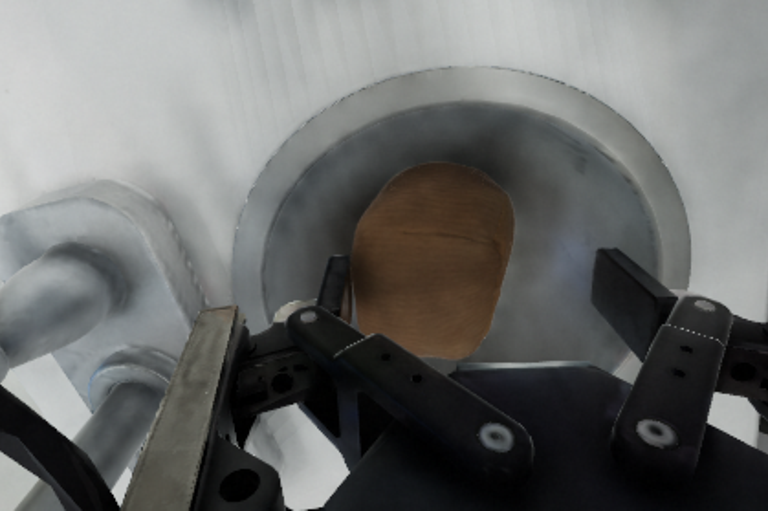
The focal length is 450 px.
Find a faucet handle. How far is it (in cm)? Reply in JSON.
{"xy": [88, 279], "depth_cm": 13.9}
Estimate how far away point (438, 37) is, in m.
0.132
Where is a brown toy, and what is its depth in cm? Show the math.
Pixel: (429, 273)
Edges: (354, 239), (505, 277)
Size in pixels = sqrt((505 - 354)^2 + (277 - 239)^2) = 156 px
Actual size: about 5.5 cm
Depth = focal length * actual size / size in pixels = 450 * 5.5 / 156 = 15.9 cm
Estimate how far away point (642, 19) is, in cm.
12.8
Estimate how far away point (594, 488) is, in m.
0.069
